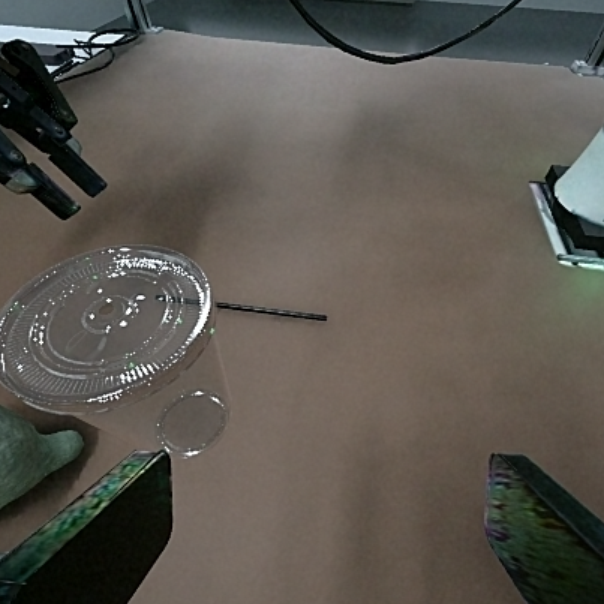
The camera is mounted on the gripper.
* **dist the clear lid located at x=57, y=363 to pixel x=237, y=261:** 275 mm
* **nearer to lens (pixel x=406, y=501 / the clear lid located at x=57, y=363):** the clear lid located at x=57, y=363
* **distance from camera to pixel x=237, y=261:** 420 mm
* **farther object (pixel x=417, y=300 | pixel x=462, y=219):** pixel x=462, y=219
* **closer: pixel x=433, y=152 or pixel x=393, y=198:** pixel x=393, y=198
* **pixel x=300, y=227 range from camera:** 462 mm
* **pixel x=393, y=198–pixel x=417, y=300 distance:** 199 mm
